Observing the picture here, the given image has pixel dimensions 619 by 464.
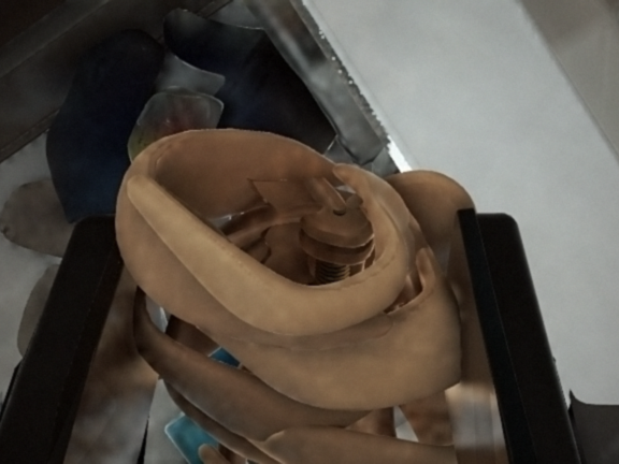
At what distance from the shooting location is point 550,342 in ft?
0.82

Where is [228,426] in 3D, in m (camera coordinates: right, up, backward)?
(-0.009, -0.021, -0.096)

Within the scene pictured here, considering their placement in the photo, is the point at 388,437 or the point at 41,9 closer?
the point at 388,437

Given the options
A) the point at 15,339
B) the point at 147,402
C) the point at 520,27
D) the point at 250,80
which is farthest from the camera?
the point at 15,339

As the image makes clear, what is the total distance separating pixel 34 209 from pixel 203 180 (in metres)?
0.44

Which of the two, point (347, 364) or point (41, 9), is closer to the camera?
point (347, 364)

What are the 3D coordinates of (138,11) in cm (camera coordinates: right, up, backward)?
(-9.0, 11.6, -46.0)

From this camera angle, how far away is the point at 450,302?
0.09 m

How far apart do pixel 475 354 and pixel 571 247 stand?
174 millimetres

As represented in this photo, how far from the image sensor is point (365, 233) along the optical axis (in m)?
0.10

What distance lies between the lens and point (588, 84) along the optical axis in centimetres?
25.9

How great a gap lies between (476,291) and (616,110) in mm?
210

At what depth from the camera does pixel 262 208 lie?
10.1 centimetres

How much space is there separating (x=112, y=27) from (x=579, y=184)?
294 millimetres

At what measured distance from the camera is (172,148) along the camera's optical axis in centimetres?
8.3

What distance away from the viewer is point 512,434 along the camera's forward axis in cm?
7.1

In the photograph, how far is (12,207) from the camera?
51.2 centimetres
